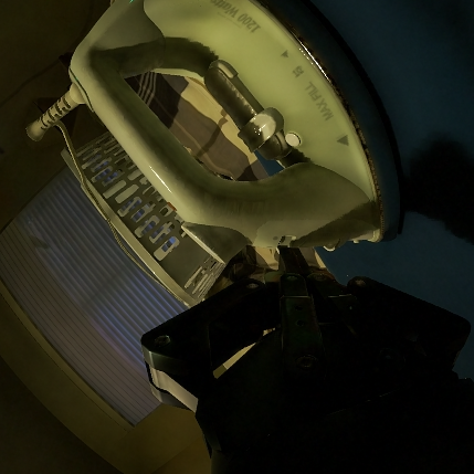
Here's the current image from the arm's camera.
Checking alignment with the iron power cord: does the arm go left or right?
left
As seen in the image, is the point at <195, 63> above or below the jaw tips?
above
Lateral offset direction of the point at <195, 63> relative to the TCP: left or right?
left
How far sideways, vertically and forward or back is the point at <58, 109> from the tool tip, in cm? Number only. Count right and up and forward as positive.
(-14.1, 10.0, 0.7)
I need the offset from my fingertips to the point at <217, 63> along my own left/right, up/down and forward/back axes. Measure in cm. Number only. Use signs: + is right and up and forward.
(-4.2, 12.0, 2.2)
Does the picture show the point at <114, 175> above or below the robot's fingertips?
above
